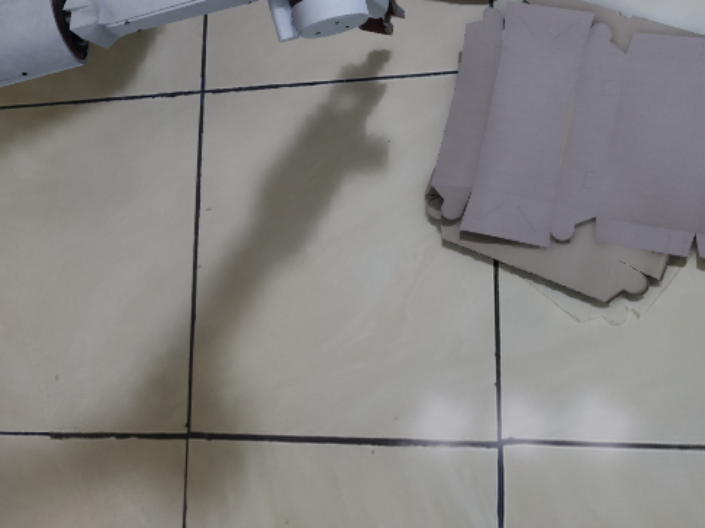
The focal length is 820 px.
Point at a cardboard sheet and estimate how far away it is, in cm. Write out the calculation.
Position in the image: (675, 97)
Opposite edges: (572, 234), (609, 27)
Apparent span = sqrt((609 - 572)**2 + (234 - 27)**2) = 210 px
True span ~ 22.6 cm
Distance = focal length * true span / apparent span = 820 * 22.6 / 210 = 88.2 cm
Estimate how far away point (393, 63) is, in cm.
93.3
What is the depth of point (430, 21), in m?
0.932
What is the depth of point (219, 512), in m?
0.886
